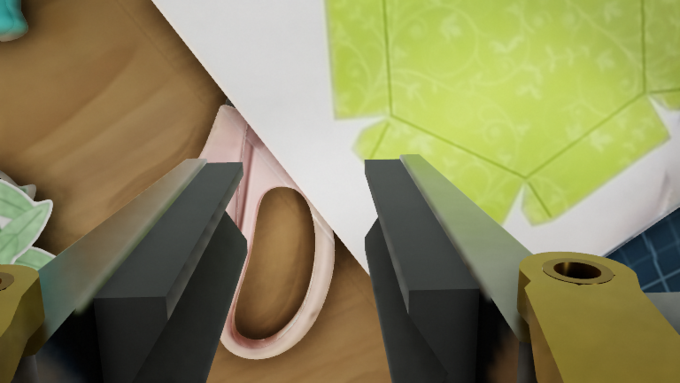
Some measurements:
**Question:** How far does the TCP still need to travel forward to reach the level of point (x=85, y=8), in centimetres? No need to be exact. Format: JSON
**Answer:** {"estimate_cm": 10}

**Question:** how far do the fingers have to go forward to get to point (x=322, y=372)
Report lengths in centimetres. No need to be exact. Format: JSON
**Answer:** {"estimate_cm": 8}

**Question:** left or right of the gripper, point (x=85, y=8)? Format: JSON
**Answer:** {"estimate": "left"}

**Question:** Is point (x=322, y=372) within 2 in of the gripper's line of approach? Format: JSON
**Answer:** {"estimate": false}

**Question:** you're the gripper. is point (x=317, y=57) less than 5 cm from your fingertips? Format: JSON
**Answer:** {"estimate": false}

